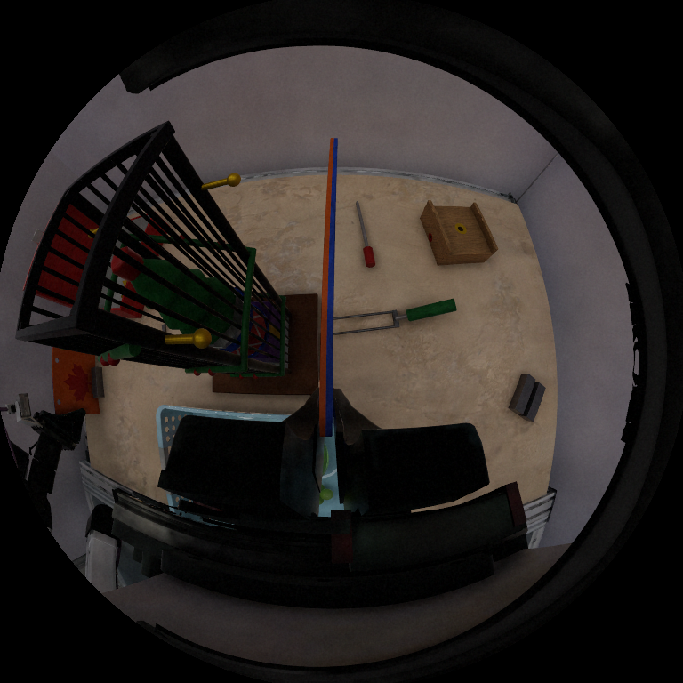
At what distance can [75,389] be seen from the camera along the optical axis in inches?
10.84

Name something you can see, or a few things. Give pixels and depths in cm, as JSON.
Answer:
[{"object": "narrow fork", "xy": [435, 310], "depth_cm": 33.0}, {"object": "thin square panel", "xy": [330, 288], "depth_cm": 7.9}, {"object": "black barred tower", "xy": [270, 378], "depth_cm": 34.6}, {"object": "light brown wooden block", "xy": [458, 245], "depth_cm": 35.5}]

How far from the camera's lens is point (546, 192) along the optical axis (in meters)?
0.344

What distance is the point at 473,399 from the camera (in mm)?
351

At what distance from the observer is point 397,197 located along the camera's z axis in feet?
1.368

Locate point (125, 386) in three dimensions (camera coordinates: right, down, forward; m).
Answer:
(-0.450, 0.094, 0.351)

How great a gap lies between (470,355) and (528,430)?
20.6 cm

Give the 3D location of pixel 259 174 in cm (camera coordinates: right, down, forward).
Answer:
(-19.5, -39.5, 45.0)

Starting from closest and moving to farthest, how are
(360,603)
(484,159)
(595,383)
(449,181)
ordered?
1. (360,603)
2. (595,383)
3. (484,159)
4. (449,181)

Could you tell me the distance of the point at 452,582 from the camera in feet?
0.057

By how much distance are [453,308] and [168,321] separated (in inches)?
13.29

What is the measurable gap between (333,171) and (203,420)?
4.23 inches

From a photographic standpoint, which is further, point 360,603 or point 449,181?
point 449,181

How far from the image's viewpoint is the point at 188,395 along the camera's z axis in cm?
35.1

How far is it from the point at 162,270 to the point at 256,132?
44.8 cm

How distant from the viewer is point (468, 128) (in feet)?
0.973

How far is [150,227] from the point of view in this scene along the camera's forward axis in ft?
1.152

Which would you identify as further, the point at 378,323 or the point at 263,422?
the point at 378,323
